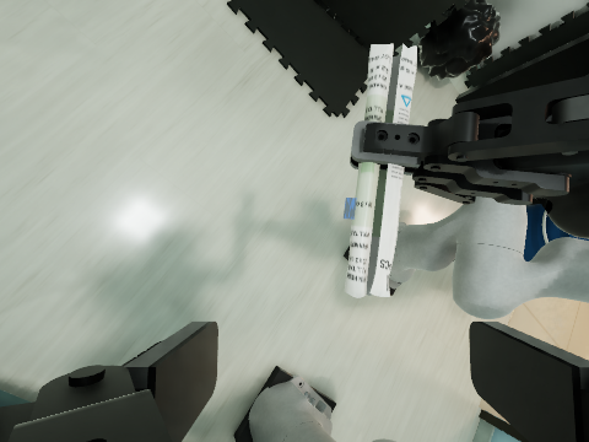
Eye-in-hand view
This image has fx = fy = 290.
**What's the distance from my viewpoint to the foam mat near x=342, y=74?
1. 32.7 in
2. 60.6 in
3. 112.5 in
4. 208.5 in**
1. 32.7 in

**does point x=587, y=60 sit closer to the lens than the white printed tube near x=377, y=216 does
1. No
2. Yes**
1. No

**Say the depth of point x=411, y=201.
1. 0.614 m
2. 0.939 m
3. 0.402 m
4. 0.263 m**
2. 0.939 m

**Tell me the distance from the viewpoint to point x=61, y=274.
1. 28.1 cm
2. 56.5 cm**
2. 56.5 cm

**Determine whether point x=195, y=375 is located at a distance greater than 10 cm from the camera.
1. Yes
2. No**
2. No

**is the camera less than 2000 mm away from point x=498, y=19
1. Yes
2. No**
1. Yes

